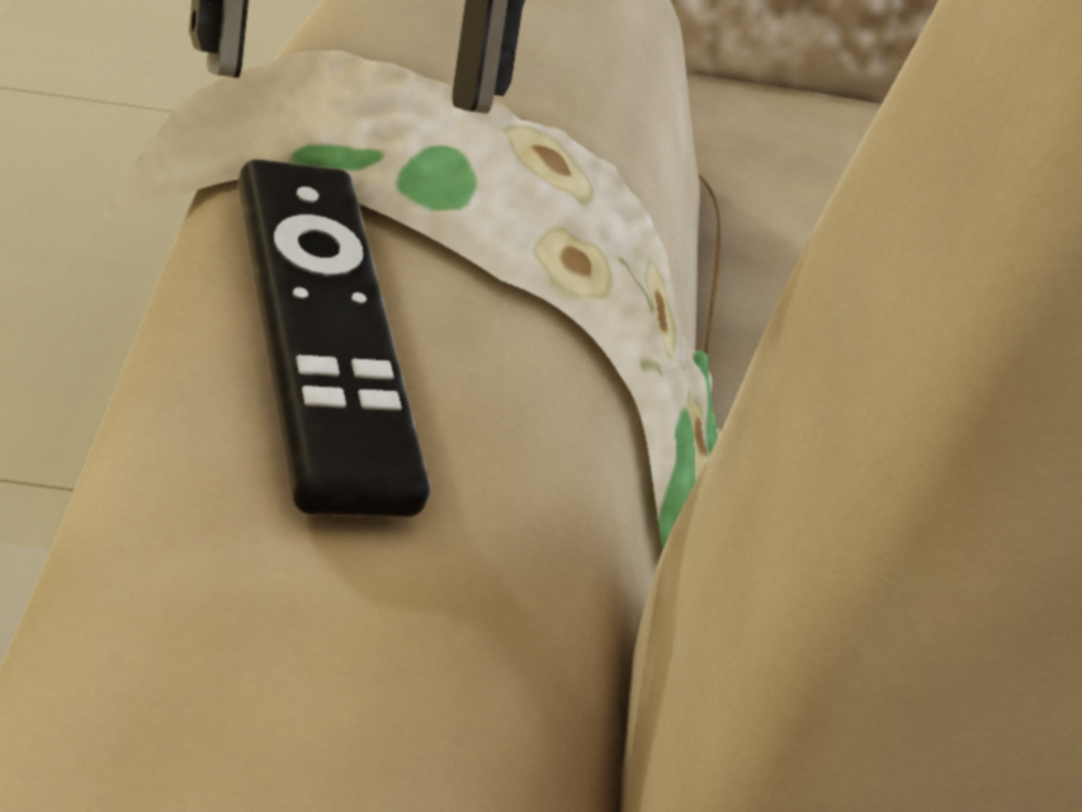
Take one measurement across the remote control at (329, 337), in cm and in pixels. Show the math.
Real size ≈ 4.2 cm
Edges: (266, 349), (390, 327)
Apparent size = √((390 - 266)² + (349 - 327)²) = 126 px
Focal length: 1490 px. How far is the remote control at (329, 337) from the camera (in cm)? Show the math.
Distance = focal length × real size / apparent size = 1490 × 4.2 / 126 = 49.7 cm
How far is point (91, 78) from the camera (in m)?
1.721
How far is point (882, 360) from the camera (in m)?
0.275
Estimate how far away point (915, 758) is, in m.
0.286
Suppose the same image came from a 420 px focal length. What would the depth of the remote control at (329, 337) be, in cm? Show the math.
Distance = focal length × real size / apparent size = 420 × 4.2 / 126 = 14.0 cm
